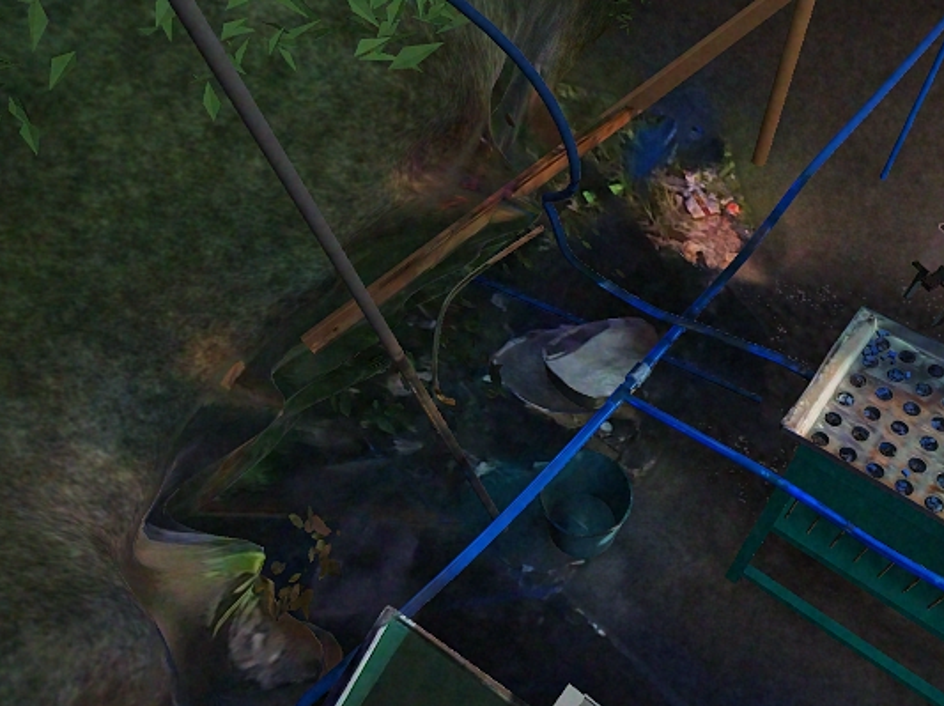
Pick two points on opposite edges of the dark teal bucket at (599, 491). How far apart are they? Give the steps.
True size: about 30.7 cm
Edges: (552, 543), (622, 467)
Size in pixels = sqrt((622 - 552)^2 + (543 - 467)^2) = 103 px
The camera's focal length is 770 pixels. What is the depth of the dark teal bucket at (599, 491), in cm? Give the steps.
Distance = focal length * true size / size in pixels = 770 * 30.7 / 103 = 229.5 cm
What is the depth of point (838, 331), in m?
2.682
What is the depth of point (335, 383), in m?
2.160
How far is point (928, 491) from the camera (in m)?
1.453
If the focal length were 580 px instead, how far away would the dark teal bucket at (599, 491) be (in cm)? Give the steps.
Distance = focal length * true size / size in pixels = 580 * 30.7 / 103 = 172.9 cm
